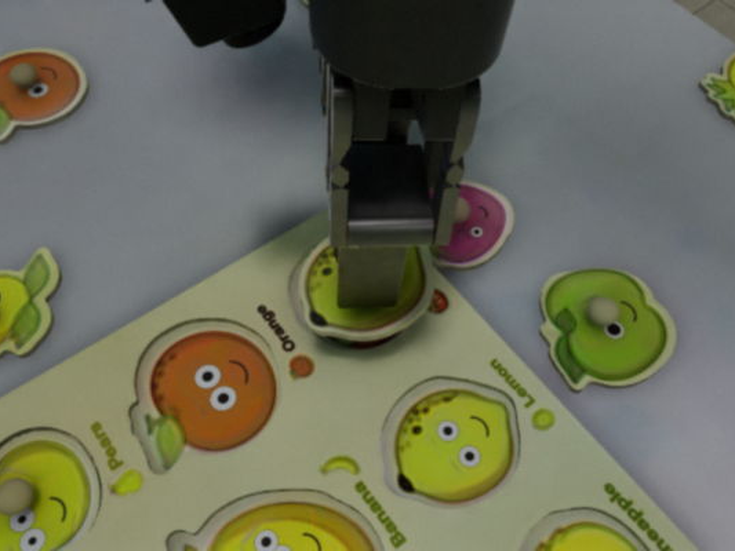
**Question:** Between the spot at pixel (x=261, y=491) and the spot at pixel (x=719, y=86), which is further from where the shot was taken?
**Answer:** The spot at pixel (x=719, y=86).

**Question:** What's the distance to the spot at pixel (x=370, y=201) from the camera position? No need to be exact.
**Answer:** 8 inches.

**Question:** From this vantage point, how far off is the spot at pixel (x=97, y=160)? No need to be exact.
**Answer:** 14 inches.

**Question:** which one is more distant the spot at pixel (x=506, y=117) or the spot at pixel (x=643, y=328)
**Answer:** The spot at pixel (x=506, y=117).

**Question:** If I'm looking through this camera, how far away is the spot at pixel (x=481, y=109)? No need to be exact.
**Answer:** 15 inches.

